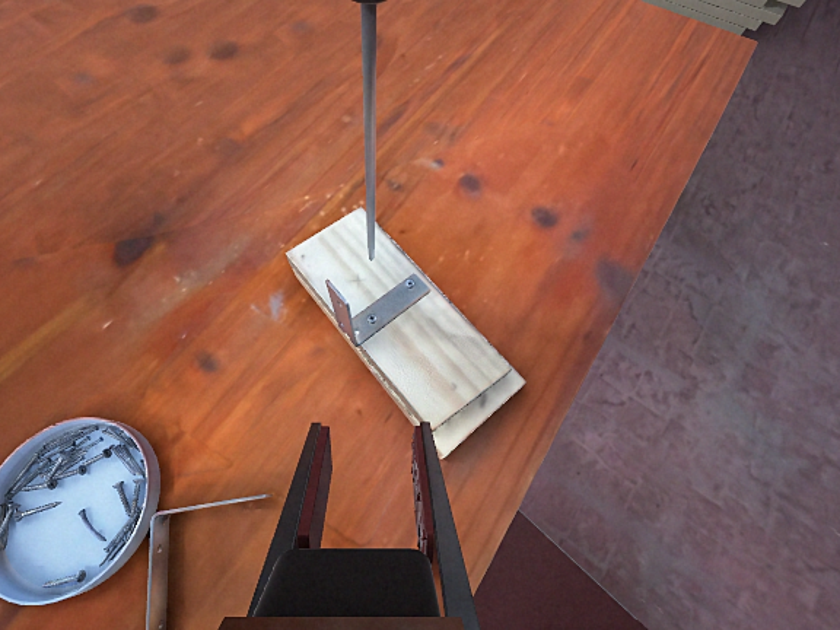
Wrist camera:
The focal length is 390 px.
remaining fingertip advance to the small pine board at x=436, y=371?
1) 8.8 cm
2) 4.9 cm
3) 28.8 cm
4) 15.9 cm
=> 1
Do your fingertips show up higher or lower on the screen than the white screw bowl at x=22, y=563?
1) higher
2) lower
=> 1
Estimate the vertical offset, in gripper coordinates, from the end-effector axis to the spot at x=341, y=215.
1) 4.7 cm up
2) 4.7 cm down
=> 1
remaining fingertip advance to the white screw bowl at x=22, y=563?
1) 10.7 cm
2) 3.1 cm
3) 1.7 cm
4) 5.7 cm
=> 2
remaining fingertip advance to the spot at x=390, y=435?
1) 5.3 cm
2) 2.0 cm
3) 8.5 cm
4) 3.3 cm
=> 3
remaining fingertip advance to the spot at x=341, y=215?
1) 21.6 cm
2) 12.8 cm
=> 1
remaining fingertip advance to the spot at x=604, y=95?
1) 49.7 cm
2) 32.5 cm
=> 2
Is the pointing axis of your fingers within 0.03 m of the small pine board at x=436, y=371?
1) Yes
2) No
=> 2
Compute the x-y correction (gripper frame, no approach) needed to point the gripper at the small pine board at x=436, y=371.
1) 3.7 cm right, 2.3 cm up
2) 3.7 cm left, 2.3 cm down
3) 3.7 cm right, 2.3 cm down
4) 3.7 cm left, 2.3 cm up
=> 3
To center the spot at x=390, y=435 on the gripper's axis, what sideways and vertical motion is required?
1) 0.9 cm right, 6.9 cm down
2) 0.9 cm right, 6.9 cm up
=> 1
